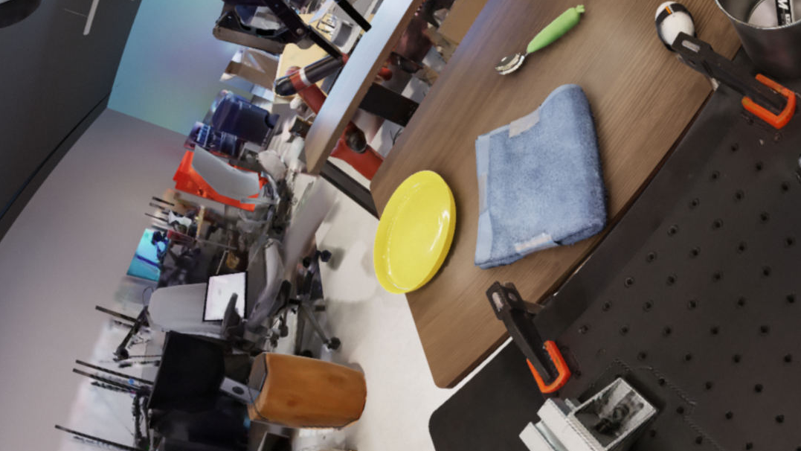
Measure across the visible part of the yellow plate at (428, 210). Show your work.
Physical size ≈ 18.3 cm
Edge pixels: (394, 293), (435, 172)
Apparent size = √((435 − 394)² + (293 − 172)²) = 128 px
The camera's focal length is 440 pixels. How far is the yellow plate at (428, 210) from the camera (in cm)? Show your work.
Depth = focal length × physical size / apparent size = 440 × 18.3 / 128 = 62.9 cm
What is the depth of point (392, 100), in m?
2.038
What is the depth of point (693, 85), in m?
0.305
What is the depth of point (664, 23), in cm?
31.1
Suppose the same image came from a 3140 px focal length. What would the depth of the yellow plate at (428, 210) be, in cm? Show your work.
Depth = focal length × physical size / apparent size = 3140 × 18.3 / 128 = 448.9 cm
